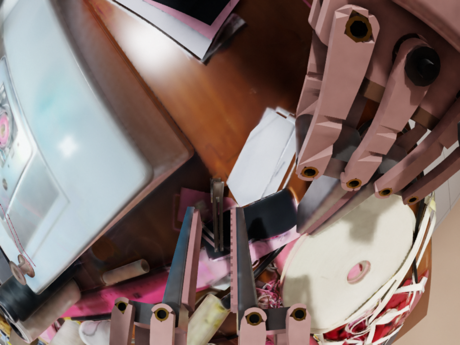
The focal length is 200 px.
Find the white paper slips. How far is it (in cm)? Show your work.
Position in the image: (258, 151)
Opposite edges: (242, 149), (286, 170)
Apparent size = sqrt((286 - 242)^2 + (170 - 149)^2) = 49 px
Real size: about 4.0 cm
Distance from the camera = focal length * real size / apparent size = 200 * 4.0 / 49 = 16.3 cm
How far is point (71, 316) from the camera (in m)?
0.20
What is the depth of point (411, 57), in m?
0.03
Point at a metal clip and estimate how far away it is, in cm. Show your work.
Position in the image: (215, 193)
Opposite edges: (217, 177), (217, 252)
Apparent size = 252 - 177 = 75 px
Real size: about 6.0 cm
Distance from the camera = focal length * real size / apparent size = 200 * 6.0 / 75 = 16.0 cm
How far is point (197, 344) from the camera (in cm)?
14.1
